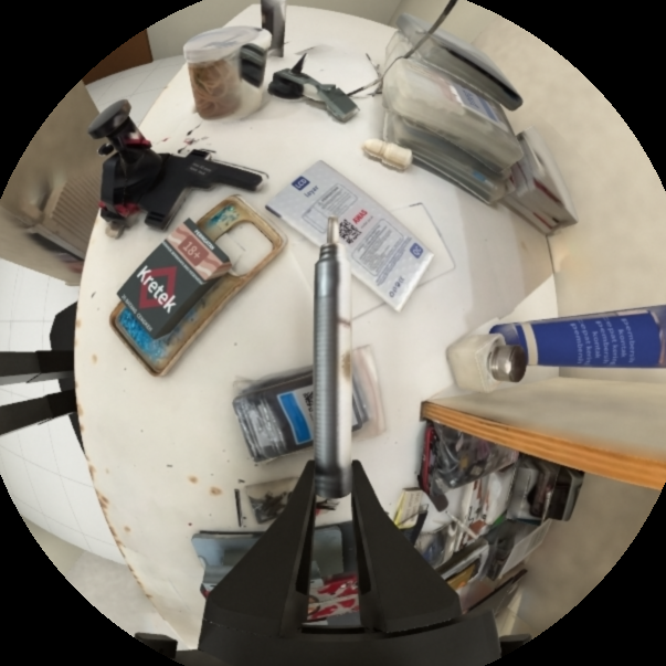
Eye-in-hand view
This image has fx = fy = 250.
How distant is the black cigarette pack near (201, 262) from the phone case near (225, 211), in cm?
6.7cm
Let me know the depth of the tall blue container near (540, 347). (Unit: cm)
19.8cm
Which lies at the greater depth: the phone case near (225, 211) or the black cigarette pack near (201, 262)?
the phone case
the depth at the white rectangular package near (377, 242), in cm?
23.7cm
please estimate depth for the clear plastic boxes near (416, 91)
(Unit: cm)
15.8cm
